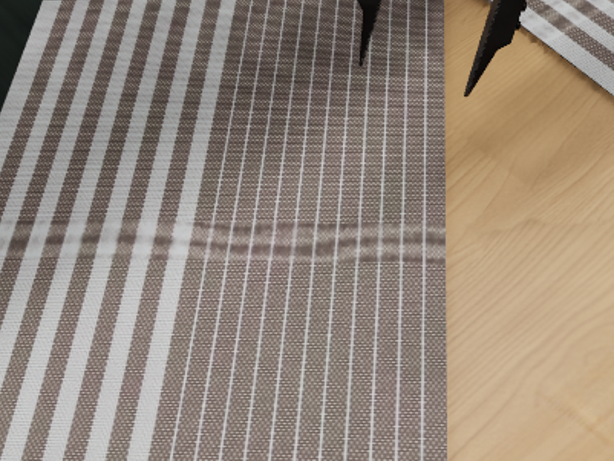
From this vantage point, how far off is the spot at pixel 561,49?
The spot at pixel 561,49 lies at roughly 63.7 cm from the camera.
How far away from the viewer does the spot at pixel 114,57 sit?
Seen from the camera, the spot at pixel 114,57 lies at a depth of 68.0 cm.
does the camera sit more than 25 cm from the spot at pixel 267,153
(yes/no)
yes
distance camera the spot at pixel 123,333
Relative to the camera, the spot at pixel 123,333 sits at a depth of 54.2 cm.
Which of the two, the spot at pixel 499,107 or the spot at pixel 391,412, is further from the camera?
Comparing how far the spot at pixel 499,107 and the spot at pixel 391,412 are from the camera, the farther is the spot at pixel 499,107.
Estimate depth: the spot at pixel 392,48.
The range from the camera to the spot at pixel 392,48 is 65.8 cm.
